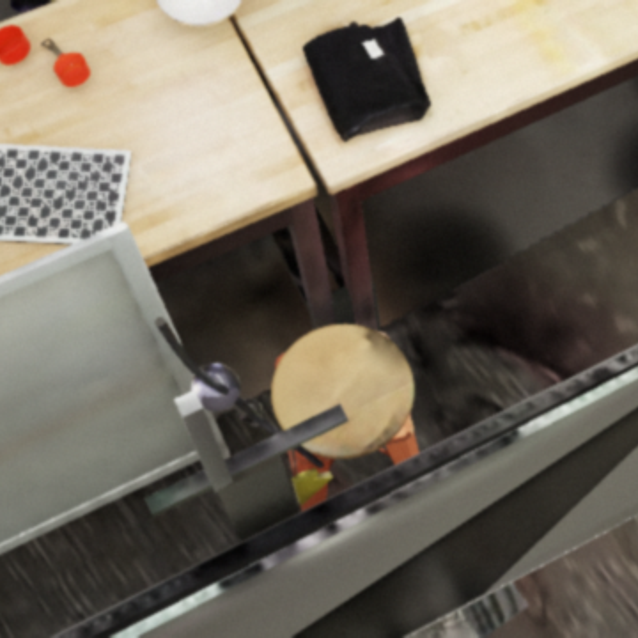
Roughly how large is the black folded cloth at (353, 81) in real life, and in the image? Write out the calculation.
Physical size ~ 19.9 cm
Edge pixels: (319, 93), (416, 60)
Apparent size = sqrt((416 - 319)**2 + (93 - 60)**2) = 102 px
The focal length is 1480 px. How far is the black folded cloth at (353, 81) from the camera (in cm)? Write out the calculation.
Depth = focal length * physical size / apparent size = 1480 * 19.9 / 102 = 288.7 cm
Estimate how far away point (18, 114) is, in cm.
282.8
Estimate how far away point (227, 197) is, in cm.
278.3
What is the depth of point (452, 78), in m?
2.905
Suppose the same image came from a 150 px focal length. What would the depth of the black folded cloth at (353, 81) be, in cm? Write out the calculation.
Depth = focal length * physical size / apparent size = 150 * 19.9 / 102 = 29.3 cm
